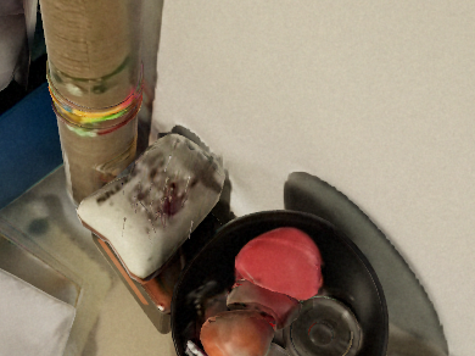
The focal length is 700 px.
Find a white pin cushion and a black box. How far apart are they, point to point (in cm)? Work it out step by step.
White pin cushion: at (140, 198), depth ≈ 46.5 cm
Black box: at (122, 276), depth ≈ 52.7 cm
Difference in the image plane ≈ 6.0 cm
Depth difference = 52.7 - 46.5 = 6.2 cm
Distance = √(difference in the image plane² + depth difference²) = √(6.0² + 6.2²) = 8.6 cm
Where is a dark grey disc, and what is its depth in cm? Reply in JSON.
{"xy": [327, 351], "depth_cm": 38.5}
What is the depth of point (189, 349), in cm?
39.4
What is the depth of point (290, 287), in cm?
38.7
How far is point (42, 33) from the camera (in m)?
0.516
